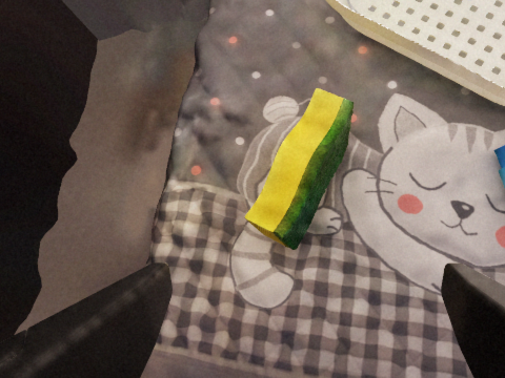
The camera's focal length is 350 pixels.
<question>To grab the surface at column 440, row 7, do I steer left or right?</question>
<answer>I'd say right.</answer>
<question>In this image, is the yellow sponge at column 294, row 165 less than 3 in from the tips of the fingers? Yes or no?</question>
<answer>No.</answer>
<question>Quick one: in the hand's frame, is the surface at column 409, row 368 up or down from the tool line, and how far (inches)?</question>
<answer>Move the gripper 5.9 in down.</answer>
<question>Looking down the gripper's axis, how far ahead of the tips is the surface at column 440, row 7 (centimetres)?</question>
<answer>Approximately 28.2 cm.</answer>
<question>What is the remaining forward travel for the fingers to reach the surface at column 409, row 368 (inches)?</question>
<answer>4.2 in ahead.</answer>
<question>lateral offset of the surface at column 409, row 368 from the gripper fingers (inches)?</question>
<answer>Maybe 2.9 in to the right.</answer>
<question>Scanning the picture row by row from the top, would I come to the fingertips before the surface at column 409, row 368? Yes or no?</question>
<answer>Yes.</answer>
